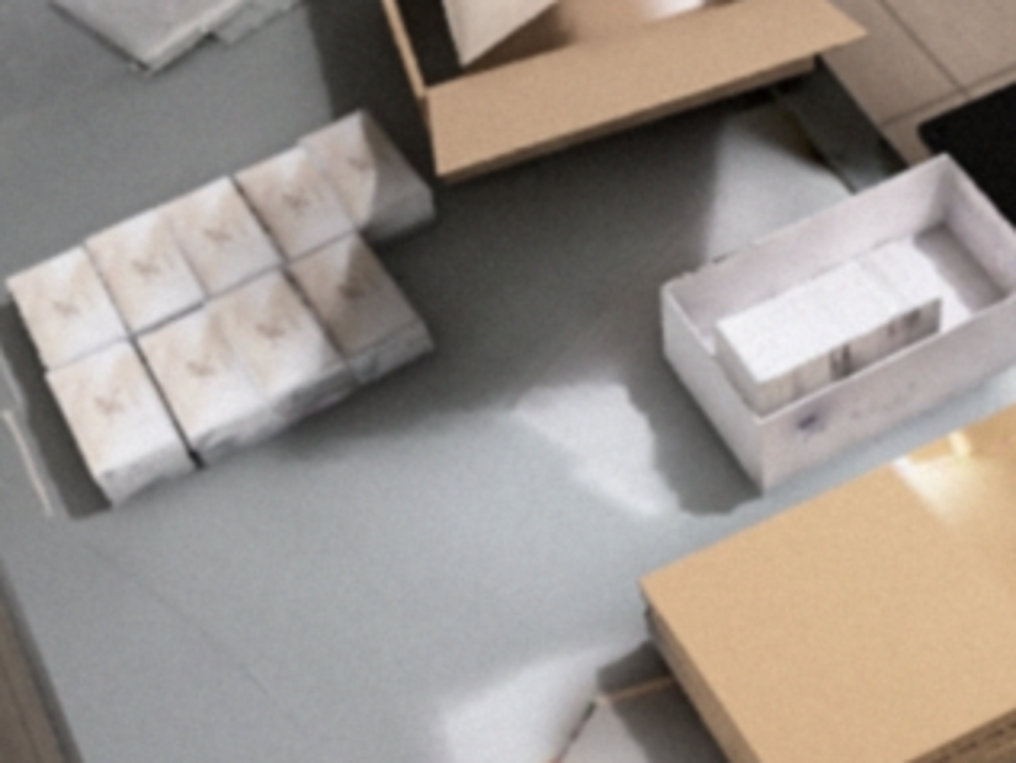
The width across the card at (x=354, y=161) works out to five centimetres.
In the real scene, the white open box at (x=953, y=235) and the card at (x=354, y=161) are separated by thirty-nine centimetres, point to point.
